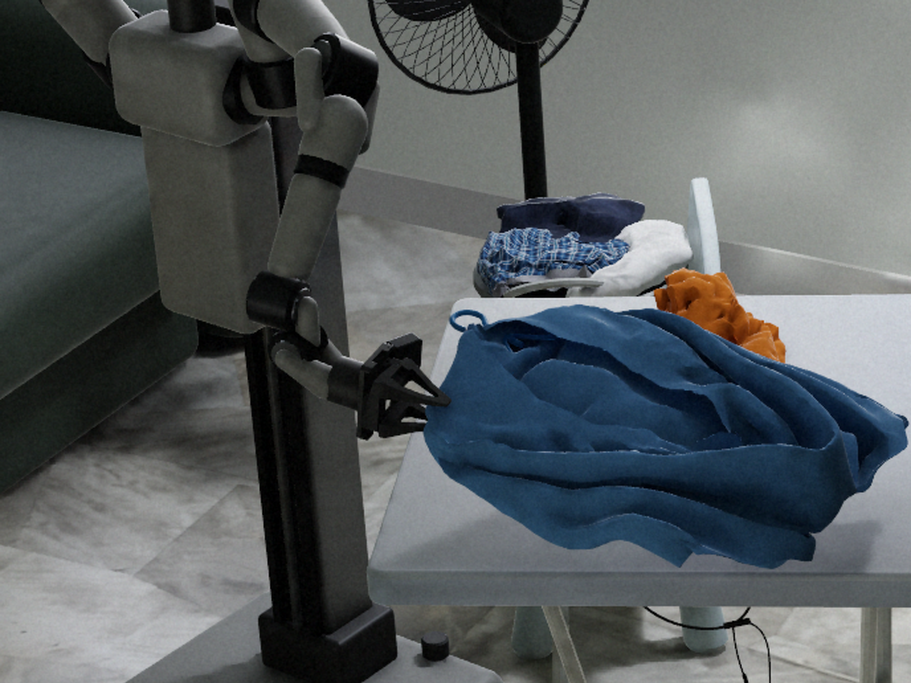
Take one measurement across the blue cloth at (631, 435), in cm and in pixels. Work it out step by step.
Real span ≈ 49.7 cm
Edges: (453, 361), (832, 520)
Span in pixels = √((832 - 453)² + (520 - 361)²) = 411 px
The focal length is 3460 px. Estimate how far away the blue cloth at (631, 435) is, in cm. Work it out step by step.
Depth = focal length · real span / span in pixels = 3460 · 49.7 / 411 = 418.4 cm
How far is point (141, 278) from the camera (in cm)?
583.8
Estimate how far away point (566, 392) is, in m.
4.11
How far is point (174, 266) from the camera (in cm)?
457.8
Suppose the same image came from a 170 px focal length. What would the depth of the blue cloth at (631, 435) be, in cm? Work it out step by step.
Depth = focal length · real span / span in pixels = 170 · 49.7 / 411 = 20.6 cm
